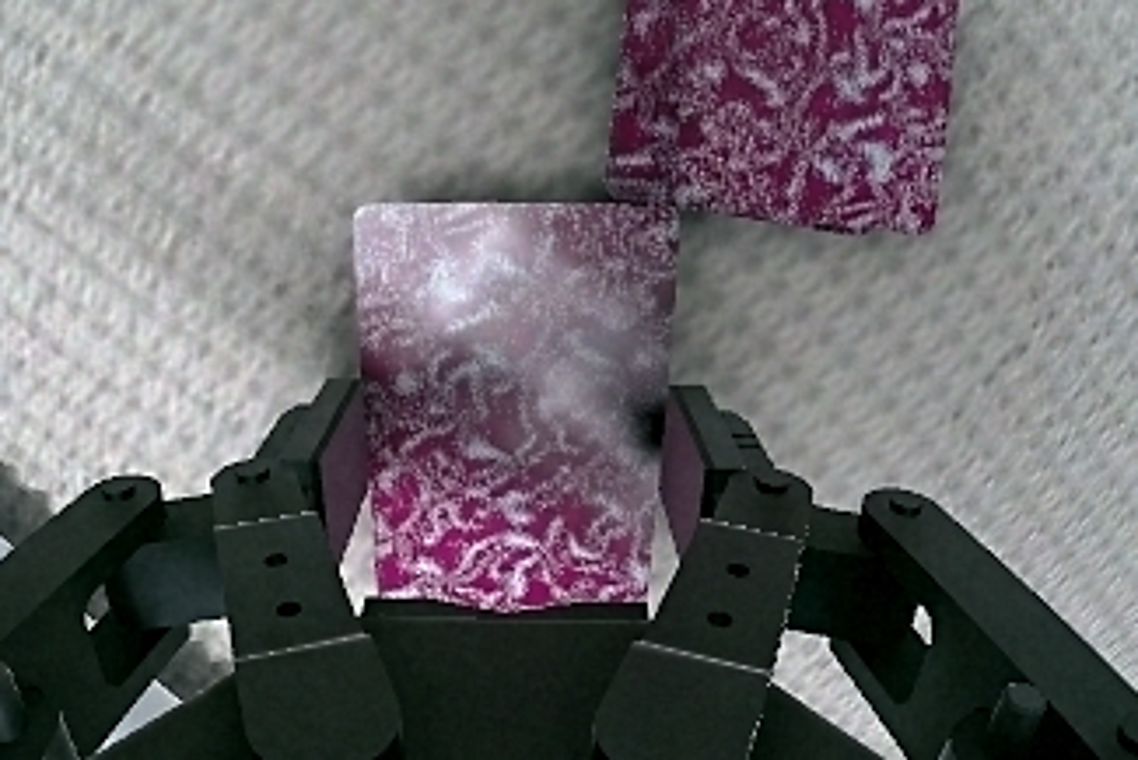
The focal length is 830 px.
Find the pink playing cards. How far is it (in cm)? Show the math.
Position in the image: (505, 302)
Opposite edges: (364, 408), (664, 408)
Size in the image = 664 - 364 = 300 px
True size ≈ 5.5 cm
Depth = focal length · true size / size in the image = 830 · 5.5 / 300 = 15.2 cm
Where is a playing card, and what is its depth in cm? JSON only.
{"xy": [779, 36], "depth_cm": 13.6}
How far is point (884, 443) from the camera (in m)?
0.176
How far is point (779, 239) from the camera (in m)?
0.159
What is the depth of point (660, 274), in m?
0.139
